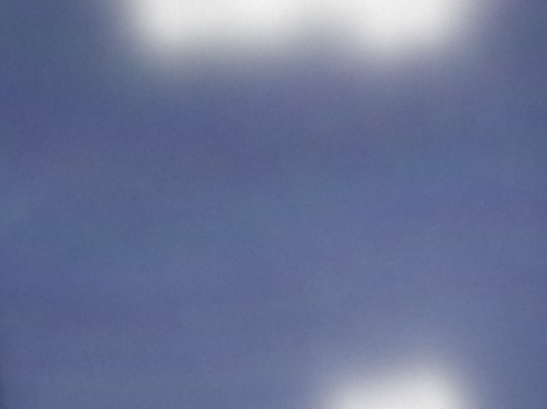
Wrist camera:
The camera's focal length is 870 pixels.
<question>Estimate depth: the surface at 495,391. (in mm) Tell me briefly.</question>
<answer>I'd say 86 millimeters.</answer>
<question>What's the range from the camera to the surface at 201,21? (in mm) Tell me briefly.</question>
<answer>About 75 millimeters.</answer>
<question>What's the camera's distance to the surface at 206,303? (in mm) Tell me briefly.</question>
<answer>83 millimeters, roughly.</answer>
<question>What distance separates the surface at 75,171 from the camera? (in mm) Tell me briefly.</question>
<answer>I'd estimate 79 millimeters.</answer>
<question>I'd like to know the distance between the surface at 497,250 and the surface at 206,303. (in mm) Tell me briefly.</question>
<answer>Estimated: 28 millimeters.</answer>
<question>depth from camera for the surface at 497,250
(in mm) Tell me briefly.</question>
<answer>The depth is 82 millimeters.</answer>
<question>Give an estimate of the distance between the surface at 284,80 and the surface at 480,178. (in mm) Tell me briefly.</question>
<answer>Around 20 millimeters, point to point.</answer>
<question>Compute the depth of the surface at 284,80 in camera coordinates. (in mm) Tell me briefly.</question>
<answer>Depth: 77 millimeters.</answer>
